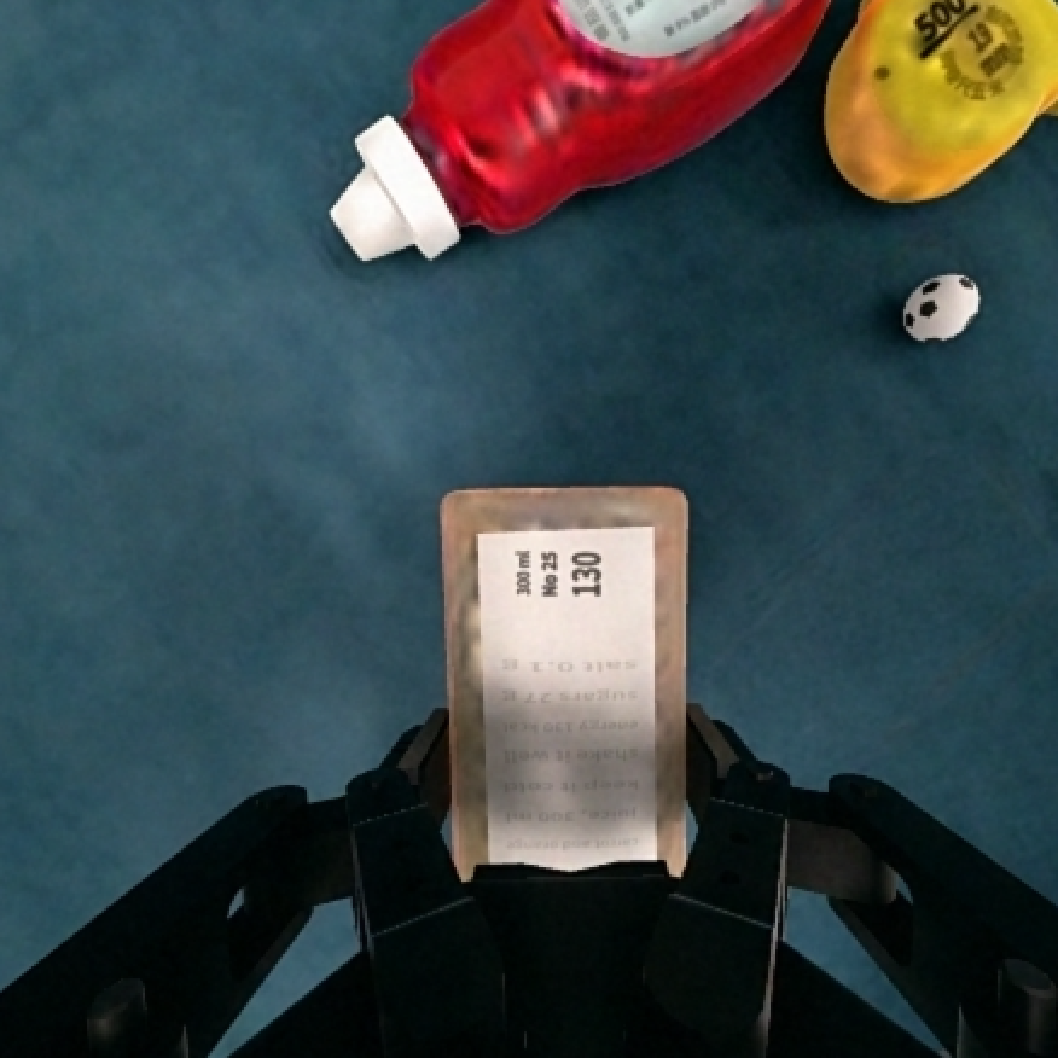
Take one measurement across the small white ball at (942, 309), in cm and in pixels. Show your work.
Physical size ≈ 2.3 cm
Opposite edges: (920, 287), (963, 330)
Size in the image = √((963 − 920)² + (330 − 287)²) = 61 px
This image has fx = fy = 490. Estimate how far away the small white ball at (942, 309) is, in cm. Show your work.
Depth = focal length × physical size ÷ size in the image = 490 × 2.3 ÷ 61 = 18.5 cm
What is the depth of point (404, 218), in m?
0.16
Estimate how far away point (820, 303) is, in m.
0.20
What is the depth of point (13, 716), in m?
0.21
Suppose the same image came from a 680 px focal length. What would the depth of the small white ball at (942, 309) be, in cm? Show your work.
Depth = focal length × physical size ÷ size in the image = 680 × 2.3 ÷ 61 = 25.6 cm
